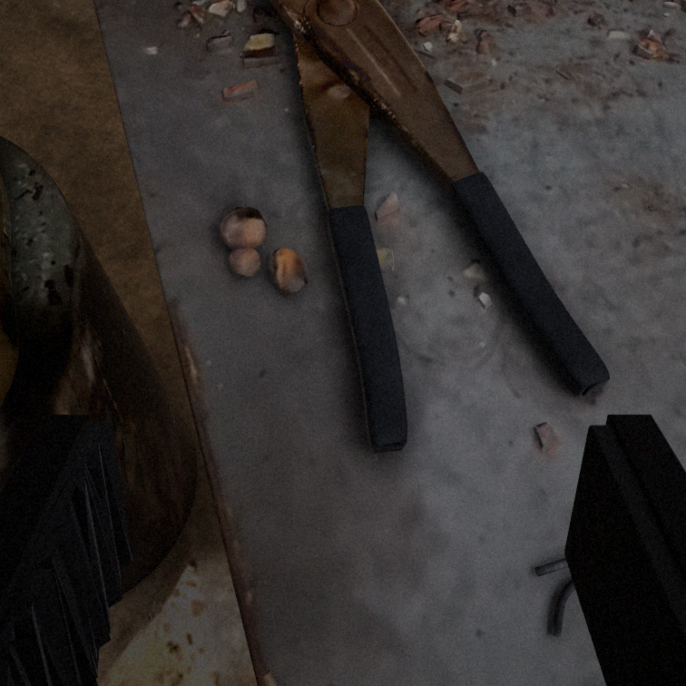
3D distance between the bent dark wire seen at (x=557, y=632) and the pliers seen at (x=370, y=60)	190 millimetres
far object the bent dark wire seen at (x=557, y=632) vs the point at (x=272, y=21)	The point at (x=272, y=21)
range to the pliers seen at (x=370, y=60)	277 millimetres
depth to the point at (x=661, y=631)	93 millimetres
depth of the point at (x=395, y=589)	221 millimetres
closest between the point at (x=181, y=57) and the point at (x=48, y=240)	The point at (x=181, y=57)
